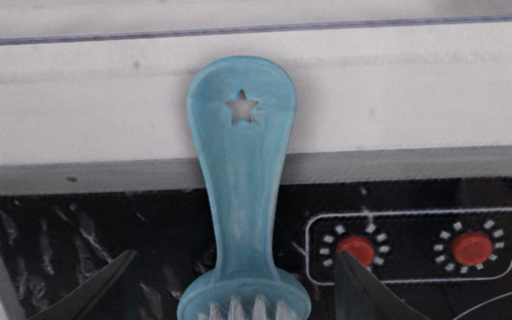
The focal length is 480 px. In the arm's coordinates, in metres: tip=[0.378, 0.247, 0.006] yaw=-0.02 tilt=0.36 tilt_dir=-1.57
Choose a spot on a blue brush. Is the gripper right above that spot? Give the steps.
Blue brush: at (231, 291)
Where the gripper would land: (240, 204)
Offset right in the image ~ -0.003 m
Offset up in the image ~ -0.022 m
Image right, in the arm's axes = (cos(yaw), sin(yaw)) = (cos(-0.02), sin(-0.02)) = (1.000, -0.020)
Image up, in the arm's axes = (-sin(yaw), cos(yaw)) = (0.020, 1.000)
Move = offset right * image right + offset up * image up = -0.003 * (1.000, -0.020) + (-0.022) * (0.020, 1.000) = (-0.003, -0.022) m
Goal = tip + move = (0.378, 0.247) + (-0.003, -0.022) = (0.375, 0.225) m
Distance to move = sqrt((-0.003)**2 + (-0.022)**2) = 0.022 m
Lined up (within 0.02 m)? 0.022 >= 0.02, so no
